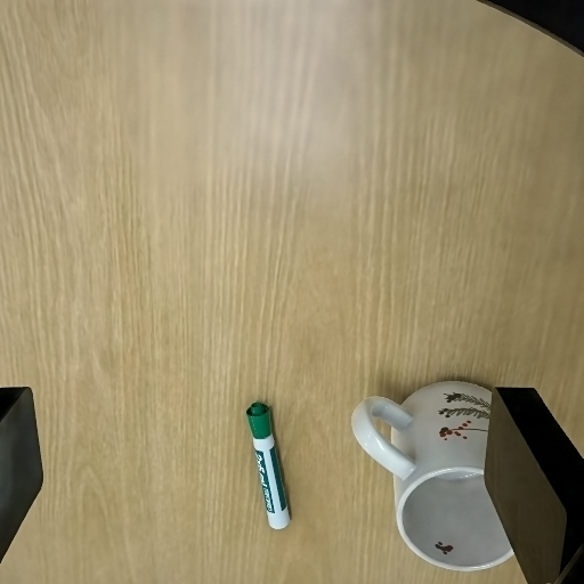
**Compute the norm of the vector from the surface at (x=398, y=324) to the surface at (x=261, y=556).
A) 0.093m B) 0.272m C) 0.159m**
B

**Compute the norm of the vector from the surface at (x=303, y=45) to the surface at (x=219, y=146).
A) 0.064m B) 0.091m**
B

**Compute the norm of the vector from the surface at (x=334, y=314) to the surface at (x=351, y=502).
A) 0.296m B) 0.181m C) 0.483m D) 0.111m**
B

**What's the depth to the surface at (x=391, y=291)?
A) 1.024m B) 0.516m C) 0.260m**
B

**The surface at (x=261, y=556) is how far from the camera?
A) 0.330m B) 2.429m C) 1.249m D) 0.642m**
D

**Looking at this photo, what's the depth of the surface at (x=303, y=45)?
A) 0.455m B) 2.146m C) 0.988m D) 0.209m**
A

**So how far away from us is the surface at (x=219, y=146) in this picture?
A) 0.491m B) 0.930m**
A

